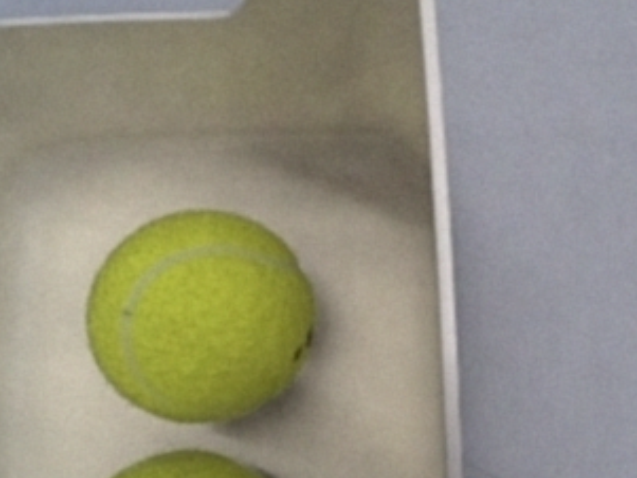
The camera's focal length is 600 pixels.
Prompt: Pixel (346, 28): less than 9.2 inches from camera?
A. Yes
B. No
Response: A

Prompt: Looking from the camera, how much further away is pixel (396, 273) than pixel (409, 89)?
A. 1 inch
B. 2 inches
Response: B

Prompt: Quick one: depth of pixel (199, 405)?
A. 14 inches
B. 7 inches
C. 3 inches
Response: B

Prompt: How far off is pixel (352, 383) from whoever took this picture?
A. 9 inches
B. 6 inches
C. 13 inches
Response: A

Prompt: Is pixel (223, 53) less than 10 inches from the camera?
A. No
B. Yes
Response: B

Prompt: What's the distance between pixel (346, 28) and pixel (199, 405)?
A. 4 inches
B. 2 inches
Response: A

